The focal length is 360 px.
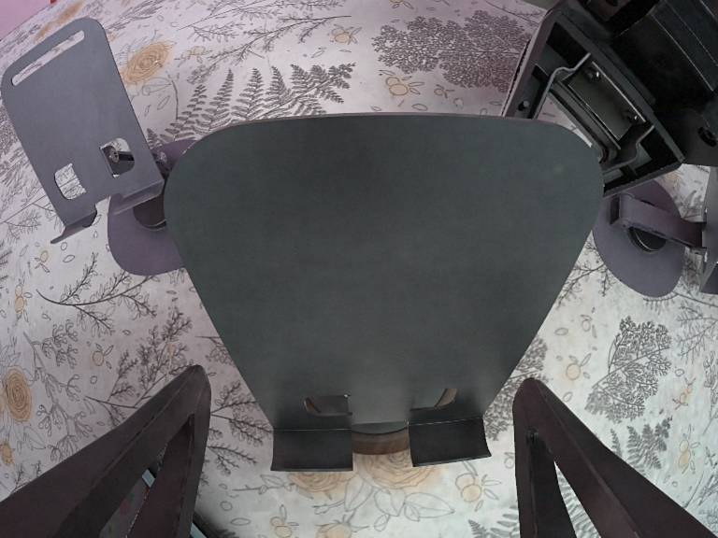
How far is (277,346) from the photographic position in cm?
7.2

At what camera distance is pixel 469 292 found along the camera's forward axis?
6.3cm

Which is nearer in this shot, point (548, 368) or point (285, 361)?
point (285, 361)

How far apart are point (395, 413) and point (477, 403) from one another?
0.025 metres

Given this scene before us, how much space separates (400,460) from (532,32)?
0.974 feet

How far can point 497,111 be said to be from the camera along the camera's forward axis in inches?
7.72

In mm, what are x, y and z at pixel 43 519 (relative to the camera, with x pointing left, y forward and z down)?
(54, 35, 43)

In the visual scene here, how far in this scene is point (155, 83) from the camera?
0.210 m

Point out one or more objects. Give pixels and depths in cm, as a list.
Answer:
- grey phone stand [93,90]: 10.4 cm

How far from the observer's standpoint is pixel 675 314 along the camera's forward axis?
0.547ft

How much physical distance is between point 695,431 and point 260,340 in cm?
27.0

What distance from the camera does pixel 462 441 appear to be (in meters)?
0.104

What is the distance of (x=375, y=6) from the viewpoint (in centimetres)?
21.9

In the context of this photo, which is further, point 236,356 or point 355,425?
point 355,425

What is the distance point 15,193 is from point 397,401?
0.323 metres

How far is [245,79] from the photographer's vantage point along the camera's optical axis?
0.675 ft

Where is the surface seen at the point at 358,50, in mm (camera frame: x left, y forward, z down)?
(0, 208, -142)
